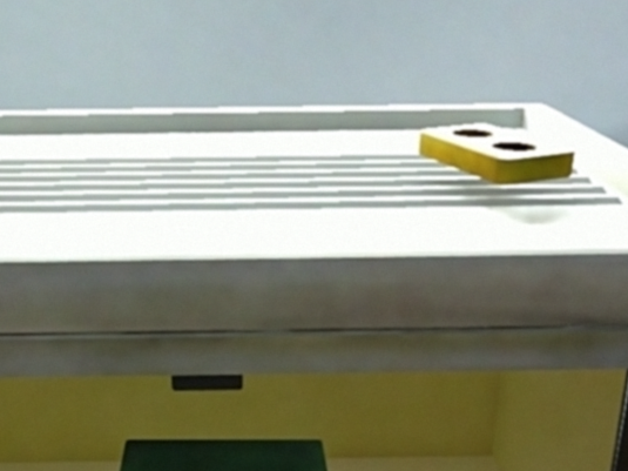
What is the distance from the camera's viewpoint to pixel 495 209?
0.263 m

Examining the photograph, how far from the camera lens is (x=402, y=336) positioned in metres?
0.207

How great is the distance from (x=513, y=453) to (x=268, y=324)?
0.225m

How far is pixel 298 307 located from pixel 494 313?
4.4cm

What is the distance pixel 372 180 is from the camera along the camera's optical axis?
28.8 centimetres

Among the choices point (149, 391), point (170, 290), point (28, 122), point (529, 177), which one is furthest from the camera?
point (149, 391)

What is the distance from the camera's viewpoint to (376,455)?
41.7cm

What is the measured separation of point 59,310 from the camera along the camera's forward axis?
196mm

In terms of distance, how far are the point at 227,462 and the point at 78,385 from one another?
207 millimetres

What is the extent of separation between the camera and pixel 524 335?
0.209m

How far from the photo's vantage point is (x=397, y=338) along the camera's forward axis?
20.7 centimetres

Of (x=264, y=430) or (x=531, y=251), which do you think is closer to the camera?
(x=531, y=251)

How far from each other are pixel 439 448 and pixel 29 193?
235mm

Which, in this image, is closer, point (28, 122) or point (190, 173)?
point (190, 173)

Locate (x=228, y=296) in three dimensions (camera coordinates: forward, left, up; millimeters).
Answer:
(199, 19, -14)

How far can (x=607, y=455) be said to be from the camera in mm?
297

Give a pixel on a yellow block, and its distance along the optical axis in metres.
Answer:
[512,148], 0.274 metres

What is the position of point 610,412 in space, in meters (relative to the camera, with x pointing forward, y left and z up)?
(0.294, -0.094, -0.057)
